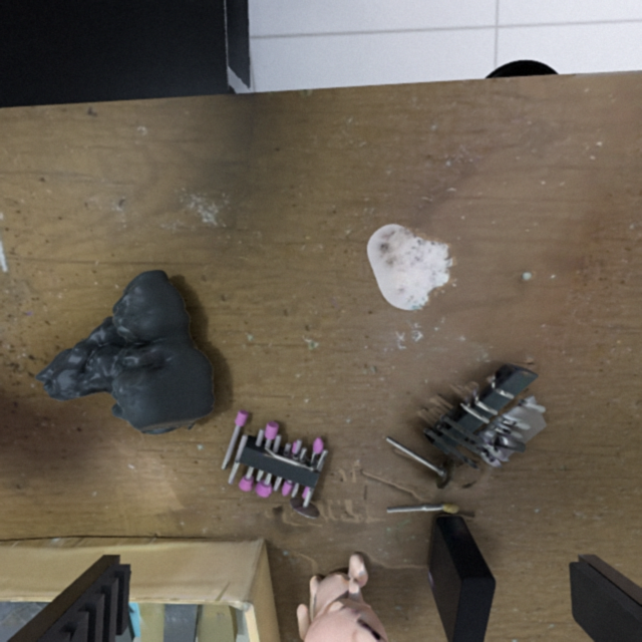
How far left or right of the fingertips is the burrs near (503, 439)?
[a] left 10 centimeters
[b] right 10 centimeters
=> b
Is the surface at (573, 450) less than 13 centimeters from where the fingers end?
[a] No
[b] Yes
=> a
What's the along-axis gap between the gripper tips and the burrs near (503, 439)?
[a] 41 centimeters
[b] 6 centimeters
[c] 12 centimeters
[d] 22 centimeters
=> c
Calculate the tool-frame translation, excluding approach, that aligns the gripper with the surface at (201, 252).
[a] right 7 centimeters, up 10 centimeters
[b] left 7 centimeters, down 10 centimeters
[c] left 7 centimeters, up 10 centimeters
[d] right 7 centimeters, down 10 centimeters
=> c
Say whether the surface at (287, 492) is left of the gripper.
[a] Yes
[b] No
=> a
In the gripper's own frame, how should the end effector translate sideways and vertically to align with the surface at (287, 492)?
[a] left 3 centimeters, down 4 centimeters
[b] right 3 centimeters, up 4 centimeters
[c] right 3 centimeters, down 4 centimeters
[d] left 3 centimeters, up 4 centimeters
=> a
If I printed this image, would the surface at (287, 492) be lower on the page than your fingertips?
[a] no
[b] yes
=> a
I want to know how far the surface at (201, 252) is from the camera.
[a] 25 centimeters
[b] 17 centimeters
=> b
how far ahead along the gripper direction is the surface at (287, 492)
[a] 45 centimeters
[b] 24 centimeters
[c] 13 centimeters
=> c
